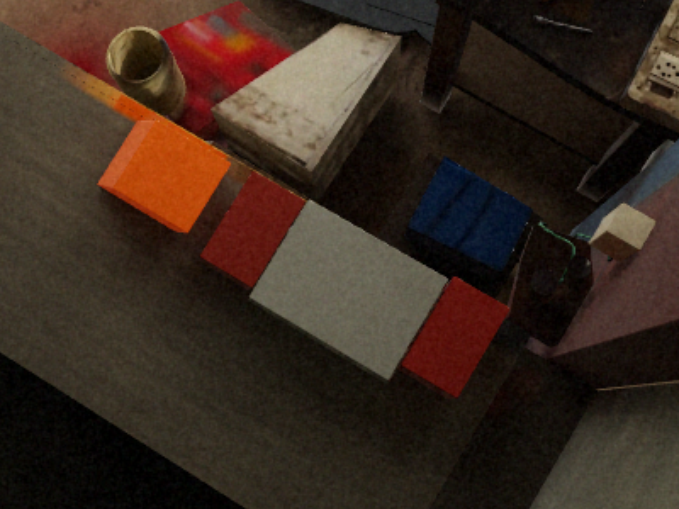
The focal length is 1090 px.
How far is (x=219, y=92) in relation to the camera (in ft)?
7.77

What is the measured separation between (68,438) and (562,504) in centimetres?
141.2

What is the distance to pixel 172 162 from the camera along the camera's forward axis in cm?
160.0

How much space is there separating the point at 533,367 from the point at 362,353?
0.29m

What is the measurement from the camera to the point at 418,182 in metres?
2.06

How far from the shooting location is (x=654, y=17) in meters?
1.84

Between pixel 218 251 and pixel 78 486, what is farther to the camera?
pixel 78 486

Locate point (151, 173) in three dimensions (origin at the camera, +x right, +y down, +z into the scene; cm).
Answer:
(-27.7, -11.9, 159.8)

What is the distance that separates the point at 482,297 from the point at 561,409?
0.24 meters

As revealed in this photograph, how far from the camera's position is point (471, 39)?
2427 millimetres

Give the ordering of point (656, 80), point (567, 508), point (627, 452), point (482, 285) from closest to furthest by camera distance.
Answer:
point (627, 452)
point (567, 508)
point (656, 80)
point (482, 285)

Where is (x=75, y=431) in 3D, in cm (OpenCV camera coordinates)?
(-61.5, 41.4, 251.0)

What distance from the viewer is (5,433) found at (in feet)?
8.24

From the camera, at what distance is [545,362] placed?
1.67 meters

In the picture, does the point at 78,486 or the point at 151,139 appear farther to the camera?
the point at 78,486

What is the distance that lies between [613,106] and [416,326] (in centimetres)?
57.2

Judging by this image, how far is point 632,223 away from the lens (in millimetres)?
1416
